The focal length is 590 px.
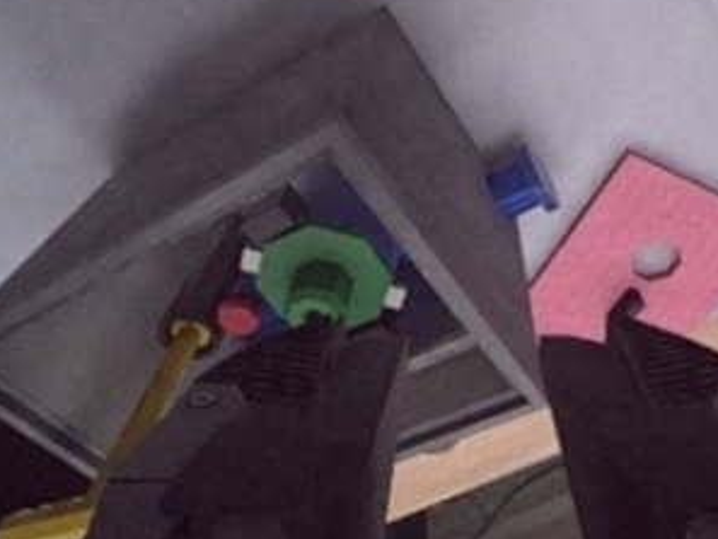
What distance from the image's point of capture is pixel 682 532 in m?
0.077

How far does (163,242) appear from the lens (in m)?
0.220

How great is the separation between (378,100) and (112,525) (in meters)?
0.169

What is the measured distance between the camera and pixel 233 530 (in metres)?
0.081

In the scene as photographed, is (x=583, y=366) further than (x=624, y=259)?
No

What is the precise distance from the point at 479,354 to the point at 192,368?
0.173 m

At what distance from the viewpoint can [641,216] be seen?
33.6cm

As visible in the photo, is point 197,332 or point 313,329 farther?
point 197,332

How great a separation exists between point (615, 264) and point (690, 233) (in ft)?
0.164

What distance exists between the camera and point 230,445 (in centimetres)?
10.0

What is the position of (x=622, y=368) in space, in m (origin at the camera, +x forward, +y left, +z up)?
(0.126, -0.059, -0.021)

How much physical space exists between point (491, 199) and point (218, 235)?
0.165 m

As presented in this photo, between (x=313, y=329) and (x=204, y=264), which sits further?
(x=204, y=264)

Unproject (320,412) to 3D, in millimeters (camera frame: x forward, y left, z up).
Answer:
(111, 6, -24)

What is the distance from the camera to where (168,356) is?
0.306 m

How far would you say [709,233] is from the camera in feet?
1.103

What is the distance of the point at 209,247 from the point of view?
0.363m
